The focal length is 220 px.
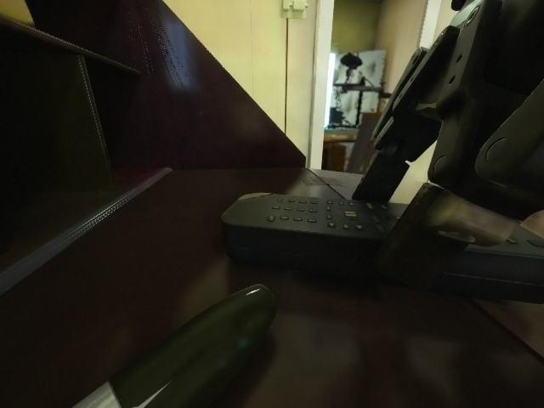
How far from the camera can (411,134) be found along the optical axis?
133 millimetres

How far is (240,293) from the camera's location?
0.265 feet

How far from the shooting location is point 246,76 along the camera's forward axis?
72.1cm

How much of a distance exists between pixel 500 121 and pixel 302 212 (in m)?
0.09

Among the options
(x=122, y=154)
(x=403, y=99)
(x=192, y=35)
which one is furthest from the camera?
(x=122, y=154)

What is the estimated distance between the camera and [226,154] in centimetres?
35.9

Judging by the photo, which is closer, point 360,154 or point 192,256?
point 192,256

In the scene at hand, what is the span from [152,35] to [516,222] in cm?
39.3

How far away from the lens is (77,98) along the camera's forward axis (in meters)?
0.21

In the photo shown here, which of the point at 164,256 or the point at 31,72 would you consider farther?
the point at 31,72

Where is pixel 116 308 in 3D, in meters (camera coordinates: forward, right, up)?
(0.099, -0.069, -0.046)

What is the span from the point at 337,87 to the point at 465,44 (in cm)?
76.4

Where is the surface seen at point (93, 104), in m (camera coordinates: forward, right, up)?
(0.211, -0.167, 0.094)

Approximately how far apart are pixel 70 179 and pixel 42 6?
0.754ft

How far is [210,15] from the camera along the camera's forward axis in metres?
0.65

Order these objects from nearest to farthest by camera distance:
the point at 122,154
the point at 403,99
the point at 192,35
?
the point at 403,99 → the point at 192,35 → the point at 122,154

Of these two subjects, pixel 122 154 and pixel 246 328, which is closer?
pixel 246 328

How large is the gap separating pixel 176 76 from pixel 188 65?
2.3 centimetres

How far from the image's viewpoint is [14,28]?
0.456 ft

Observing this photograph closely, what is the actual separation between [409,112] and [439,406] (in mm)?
128

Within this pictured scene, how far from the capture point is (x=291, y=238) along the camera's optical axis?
0.366 ft

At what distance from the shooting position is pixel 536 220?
263 millimetres

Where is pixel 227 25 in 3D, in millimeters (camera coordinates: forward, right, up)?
(666, -133, 532)
